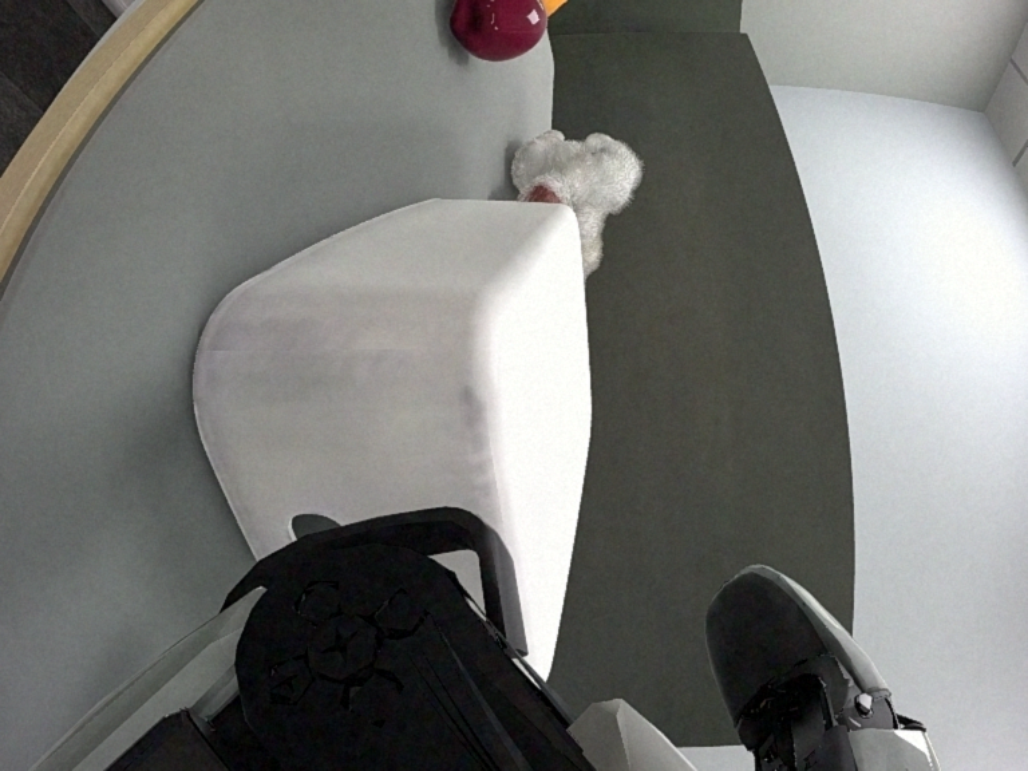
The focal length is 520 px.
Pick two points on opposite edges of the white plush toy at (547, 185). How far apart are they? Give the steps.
True span ≈ 12.3 cm
Opposite edges: (511, 166), (607, 216)
Span in pixels = √((607 − 511)² + (216 − 166)²) = 108 px
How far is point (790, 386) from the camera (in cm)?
78.8
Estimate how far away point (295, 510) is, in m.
0.152
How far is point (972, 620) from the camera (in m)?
0.980
